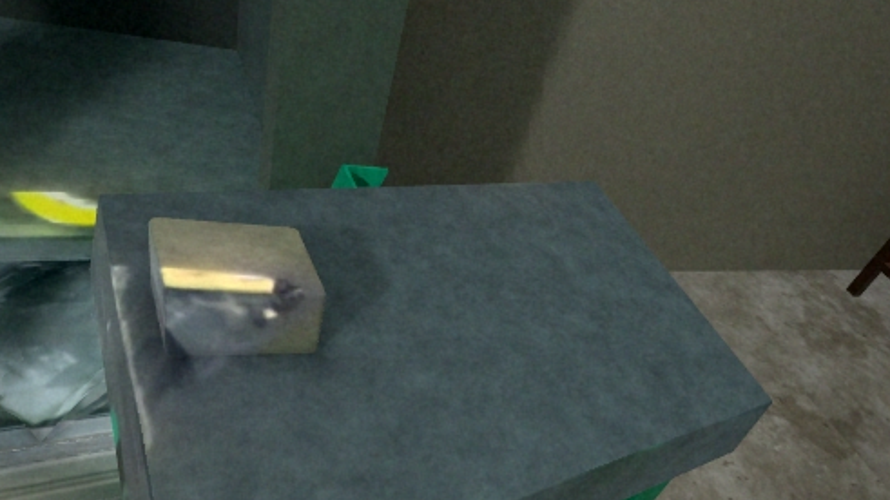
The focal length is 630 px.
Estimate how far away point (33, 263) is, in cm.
69.7
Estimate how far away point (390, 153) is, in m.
1.09
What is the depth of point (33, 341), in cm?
59.1
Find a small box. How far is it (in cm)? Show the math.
Location: (203, 303)
Opposite edges: (152, 287), (320, 283)
Size in the image = sqrt((320 - 152)^2 + (287 - 283)^2) = 168 px
Actual size: about 7.6 cm
Depth = focal length * actual size / size in the image = 630 * 7.6 / 168 = 28.5 cm
